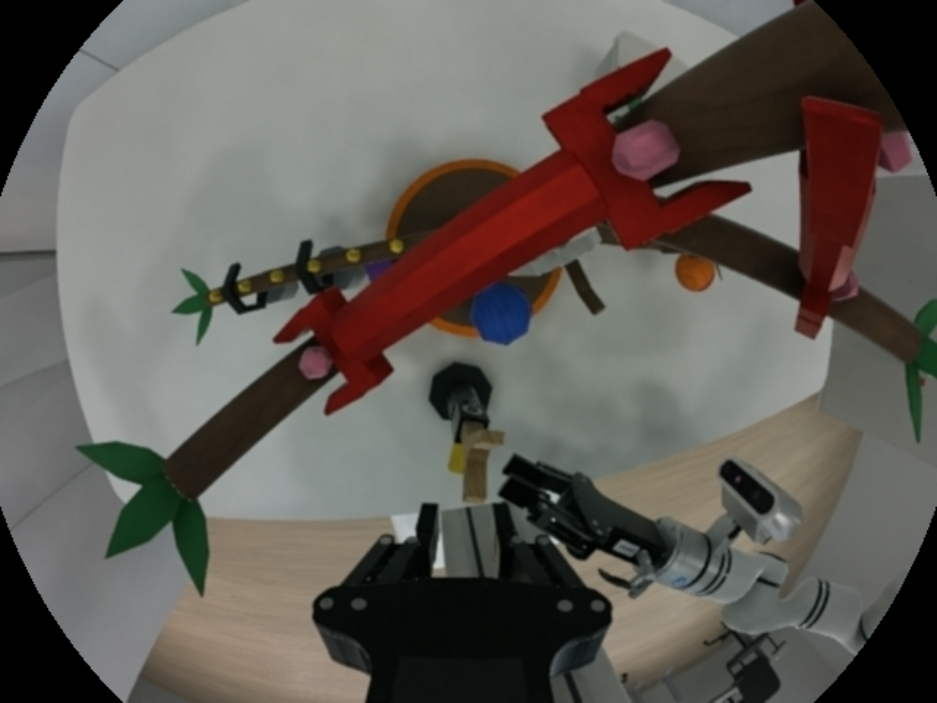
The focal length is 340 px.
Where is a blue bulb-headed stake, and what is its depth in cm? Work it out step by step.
Pixel: (497, 324)
Opposite edges: (494, 342), (508, 285)
Apparent size = √((508 - 494)² + (342 - 285)²) = 59 px
True size ≈ 3.2 cm
Depth = focal length × true size / apparent size = 340 × 3.2 / 59 = 18.4 cm
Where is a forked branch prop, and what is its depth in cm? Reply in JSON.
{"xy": [479, 454], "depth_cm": 18.6}
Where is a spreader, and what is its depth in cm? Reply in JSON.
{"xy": [819, 229], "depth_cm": 2.3}
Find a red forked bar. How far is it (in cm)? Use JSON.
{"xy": [517, 213], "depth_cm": 4.4}
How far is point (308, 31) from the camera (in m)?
0.199
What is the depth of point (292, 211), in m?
0.242
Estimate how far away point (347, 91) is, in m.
0.224
